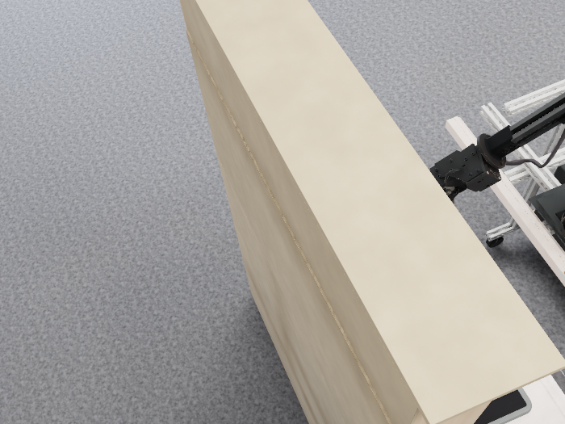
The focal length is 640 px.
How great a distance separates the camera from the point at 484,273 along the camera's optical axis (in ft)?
1.766

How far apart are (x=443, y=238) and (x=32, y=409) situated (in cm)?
135.8

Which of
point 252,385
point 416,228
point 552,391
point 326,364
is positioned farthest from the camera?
point 252,385

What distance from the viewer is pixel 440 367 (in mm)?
501

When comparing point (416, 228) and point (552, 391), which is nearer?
point (416, 228)

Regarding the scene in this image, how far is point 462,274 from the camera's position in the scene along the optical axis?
1.768 feet

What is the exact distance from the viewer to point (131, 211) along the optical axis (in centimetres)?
185.8

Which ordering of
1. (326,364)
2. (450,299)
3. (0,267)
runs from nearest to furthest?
(450,299)
(326,364)
(0,267)

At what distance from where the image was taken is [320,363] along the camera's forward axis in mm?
914

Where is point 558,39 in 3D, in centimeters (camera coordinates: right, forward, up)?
(86.5, 208.9, 54.4)

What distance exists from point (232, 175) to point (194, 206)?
2.696 feet

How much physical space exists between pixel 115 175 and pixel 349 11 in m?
0.989

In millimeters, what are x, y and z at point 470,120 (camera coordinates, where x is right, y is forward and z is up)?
(552, 1950, 272)

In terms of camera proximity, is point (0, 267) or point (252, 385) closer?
point (252, 385)

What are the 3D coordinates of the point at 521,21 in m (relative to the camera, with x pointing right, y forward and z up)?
(0.773, 2.141, 0.621)

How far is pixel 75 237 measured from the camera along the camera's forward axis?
182.2 centimetres

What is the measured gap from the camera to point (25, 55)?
2.226m

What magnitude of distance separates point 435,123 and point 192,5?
1311 mm

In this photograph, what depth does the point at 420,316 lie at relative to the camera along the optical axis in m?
0.522

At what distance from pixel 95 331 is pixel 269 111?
1.215m

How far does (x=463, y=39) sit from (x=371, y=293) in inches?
70.05

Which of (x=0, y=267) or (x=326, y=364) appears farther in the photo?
(x=0, y=267)

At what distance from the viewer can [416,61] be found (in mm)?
2083
